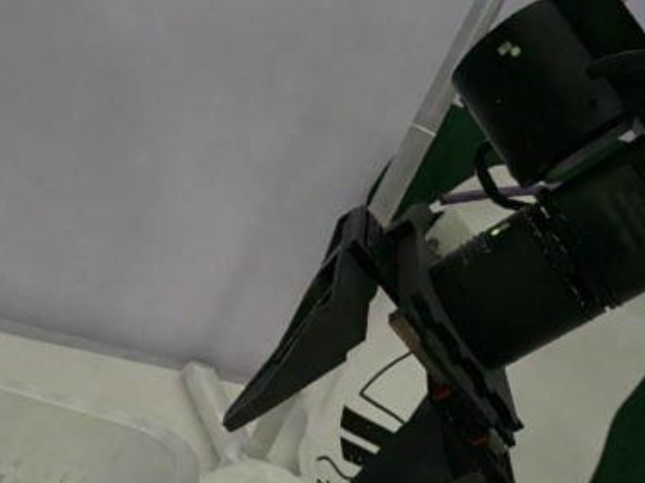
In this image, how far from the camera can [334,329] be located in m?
0.265

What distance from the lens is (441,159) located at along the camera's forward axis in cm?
70.7

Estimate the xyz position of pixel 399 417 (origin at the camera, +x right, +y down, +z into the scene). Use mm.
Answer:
(69, 159, 611)

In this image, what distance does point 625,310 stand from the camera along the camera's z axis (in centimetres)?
53.3

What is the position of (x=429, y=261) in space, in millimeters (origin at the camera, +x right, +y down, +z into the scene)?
(50, 10, 320)

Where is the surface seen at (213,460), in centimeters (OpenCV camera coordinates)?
(-10.2, 20.6, 63.3)

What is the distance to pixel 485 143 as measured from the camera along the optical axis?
32.0 cm

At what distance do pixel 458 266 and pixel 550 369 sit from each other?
0.297 m

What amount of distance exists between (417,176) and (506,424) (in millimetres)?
457

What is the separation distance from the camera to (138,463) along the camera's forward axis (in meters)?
0.429

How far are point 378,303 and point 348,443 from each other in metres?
0.166

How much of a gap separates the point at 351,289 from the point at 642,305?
1.112 feet

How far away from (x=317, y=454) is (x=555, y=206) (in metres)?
0.457

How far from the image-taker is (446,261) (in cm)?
30.3

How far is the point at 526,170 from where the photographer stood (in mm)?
287

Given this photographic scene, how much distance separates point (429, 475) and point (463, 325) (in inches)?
2.72

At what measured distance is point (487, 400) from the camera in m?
0.289

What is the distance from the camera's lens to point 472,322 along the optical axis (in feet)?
0.934
